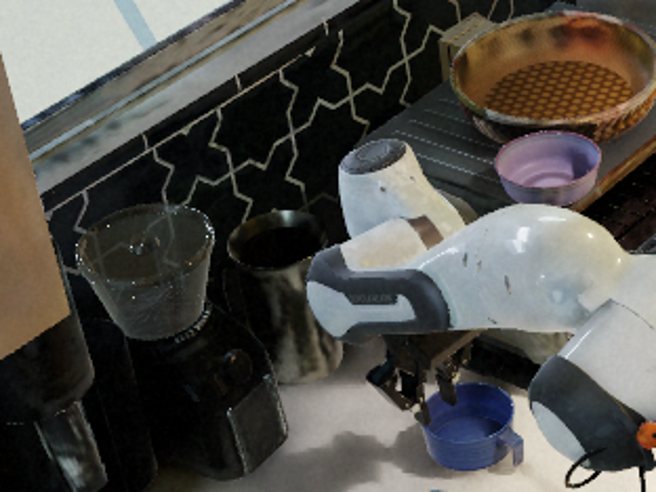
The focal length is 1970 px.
Relative to the camera, the coffee grinder at x=135, y=249 sits at a depth of 2.2 m.
The vector from point x=533, y=293 to the light purple bowl at x=526, y=181 has a length of 0.6 m.
From the lens, the light purple bowl at x=526, y=181 is about 2.2 m away.
